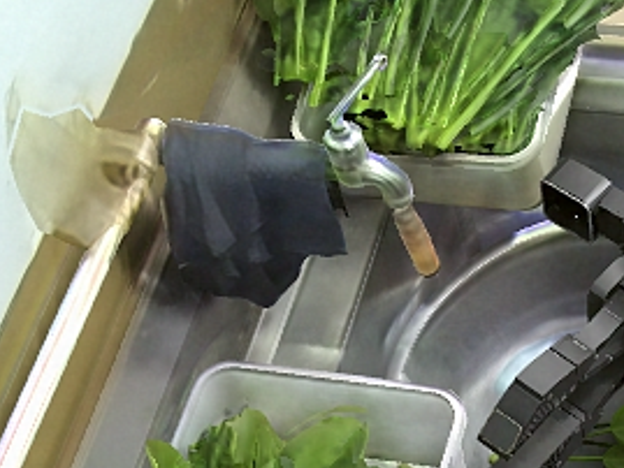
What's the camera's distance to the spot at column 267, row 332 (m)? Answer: 1.75 meters
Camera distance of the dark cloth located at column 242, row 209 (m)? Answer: 1.58 meters
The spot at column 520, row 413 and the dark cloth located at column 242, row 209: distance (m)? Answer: 0.28 meters
